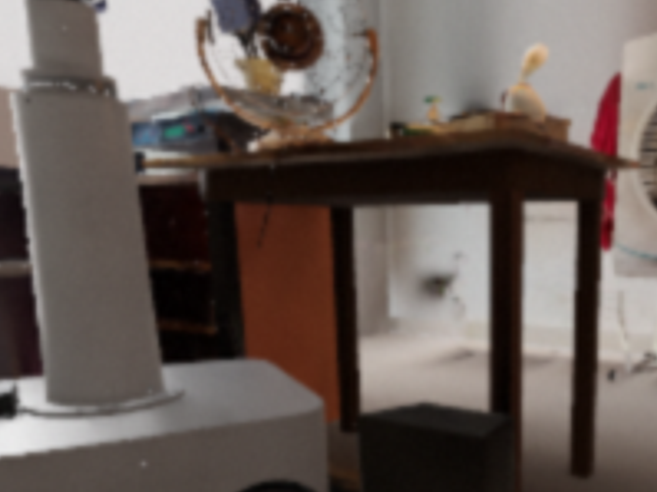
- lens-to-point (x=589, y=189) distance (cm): 138.7
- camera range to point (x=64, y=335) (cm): 115.9
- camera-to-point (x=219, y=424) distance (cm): 103.3
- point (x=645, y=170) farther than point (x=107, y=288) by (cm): 118.3
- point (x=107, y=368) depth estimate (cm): 115.9
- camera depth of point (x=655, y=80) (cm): 228.6
